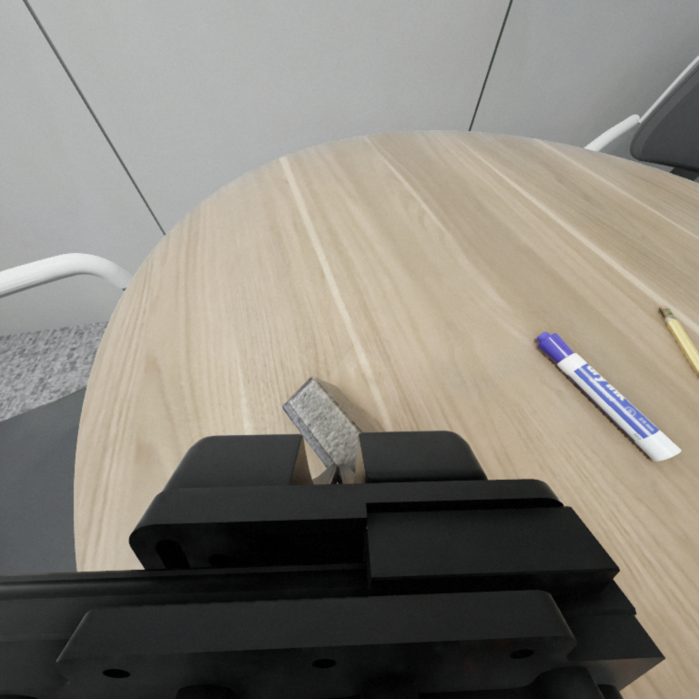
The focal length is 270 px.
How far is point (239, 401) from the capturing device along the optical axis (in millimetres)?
225

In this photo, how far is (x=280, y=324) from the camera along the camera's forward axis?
27.0 centimetres

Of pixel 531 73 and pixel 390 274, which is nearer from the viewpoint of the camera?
pixel 390 274

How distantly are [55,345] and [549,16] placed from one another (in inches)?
75.13

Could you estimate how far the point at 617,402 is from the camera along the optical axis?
0.215m

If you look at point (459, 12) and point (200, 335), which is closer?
point (200, 335)

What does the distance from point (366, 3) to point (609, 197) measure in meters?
0.664

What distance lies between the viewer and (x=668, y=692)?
0.143 meters

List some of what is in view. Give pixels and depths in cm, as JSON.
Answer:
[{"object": "yellow pencil", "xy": [665, 310], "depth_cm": 28.6}, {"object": "blue marker", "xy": [637, 430], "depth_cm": 20.6}]

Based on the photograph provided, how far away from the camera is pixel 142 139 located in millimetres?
707

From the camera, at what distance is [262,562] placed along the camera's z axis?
0.043m

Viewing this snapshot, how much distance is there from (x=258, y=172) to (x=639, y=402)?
0.557 metres

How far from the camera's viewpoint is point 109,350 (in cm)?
24.8

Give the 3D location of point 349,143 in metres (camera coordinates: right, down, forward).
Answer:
(0.001, -0.388, 0.511)

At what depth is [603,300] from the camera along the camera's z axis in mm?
300

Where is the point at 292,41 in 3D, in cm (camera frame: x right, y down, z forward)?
(-13.0, -70.5, 62.2)

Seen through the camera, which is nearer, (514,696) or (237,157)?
(514,696)

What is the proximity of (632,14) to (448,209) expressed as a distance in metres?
0.945
